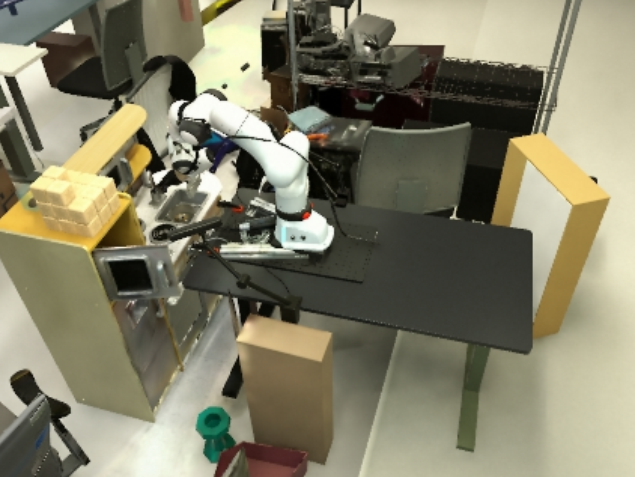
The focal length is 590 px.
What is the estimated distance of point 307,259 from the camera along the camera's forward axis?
2.209 meters

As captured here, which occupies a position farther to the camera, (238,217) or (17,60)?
(17,60)

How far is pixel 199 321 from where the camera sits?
2.805 metres

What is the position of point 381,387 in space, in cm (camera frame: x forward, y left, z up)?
(263.0, -28.2, -65.8)

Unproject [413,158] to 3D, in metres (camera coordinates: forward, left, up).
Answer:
(2.476, -0.398, 0.333)

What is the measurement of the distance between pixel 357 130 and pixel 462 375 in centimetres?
148.6

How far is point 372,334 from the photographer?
284.8 cm

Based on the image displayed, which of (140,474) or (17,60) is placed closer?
(140,474)

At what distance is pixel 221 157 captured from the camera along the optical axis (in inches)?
155.12

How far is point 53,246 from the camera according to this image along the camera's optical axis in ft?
6.133

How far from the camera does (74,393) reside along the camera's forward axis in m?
2.550

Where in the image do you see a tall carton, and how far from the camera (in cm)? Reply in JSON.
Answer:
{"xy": [273, 352], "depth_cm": 195.8}

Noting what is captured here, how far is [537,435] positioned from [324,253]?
46.63 inches

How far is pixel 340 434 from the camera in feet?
8.095

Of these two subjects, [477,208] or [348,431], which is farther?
[477,208]

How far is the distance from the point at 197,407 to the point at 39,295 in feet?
2.806

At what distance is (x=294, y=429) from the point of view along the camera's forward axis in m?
2.252

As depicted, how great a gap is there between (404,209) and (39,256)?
1511 mm
